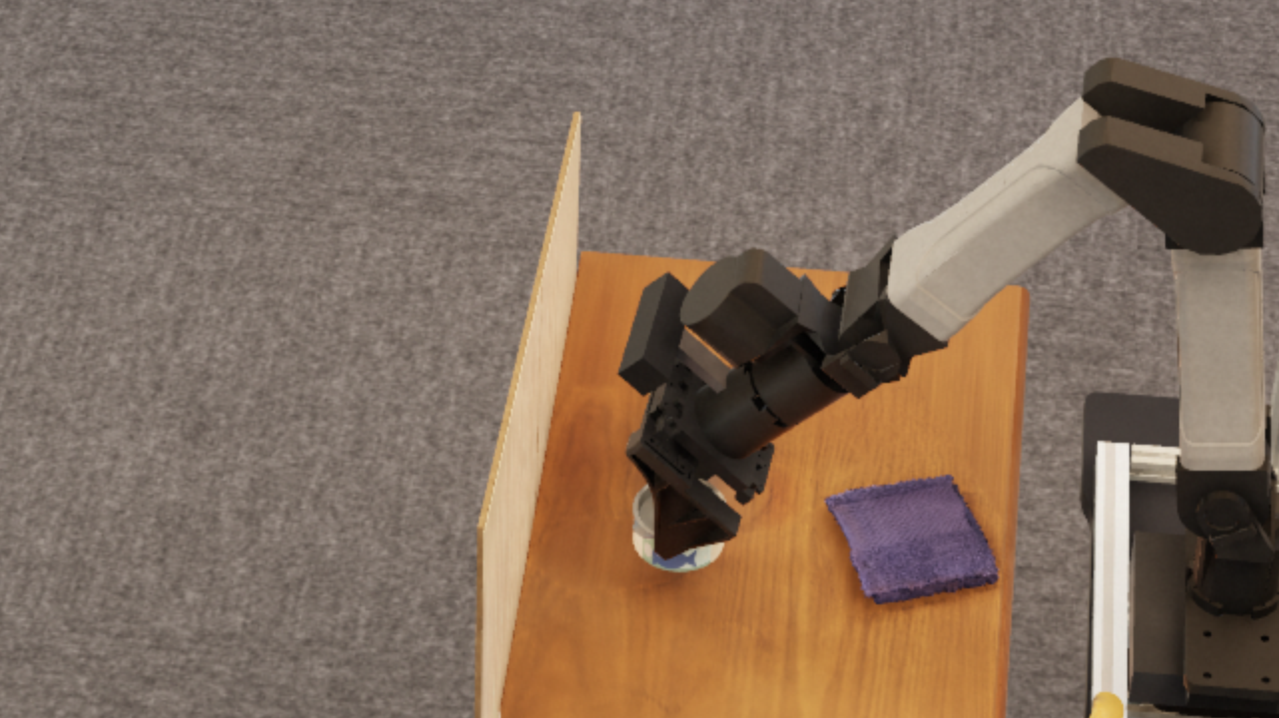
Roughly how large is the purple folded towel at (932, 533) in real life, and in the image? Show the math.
True size ~ 10.0 cm
Edges: (850, 550), (979, 524)
Size in pixels = sqrt((979 - 850)**2 + (550 - 524)**2) = 132 px
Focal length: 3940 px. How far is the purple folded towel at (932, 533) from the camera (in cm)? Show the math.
Depth = focal length * true size / size in pixels = 3940 * 10.0 / 132 = 298.5 cm
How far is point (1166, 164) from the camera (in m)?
2.453
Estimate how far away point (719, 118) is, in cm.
432.5
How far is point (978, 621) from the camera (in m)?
2.815
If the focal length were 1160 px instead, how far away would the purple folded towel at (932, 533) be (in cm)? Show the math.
Depth = focal length * true size / size in pixels = 1160 * 10.0 / 132 = 87.9 cm
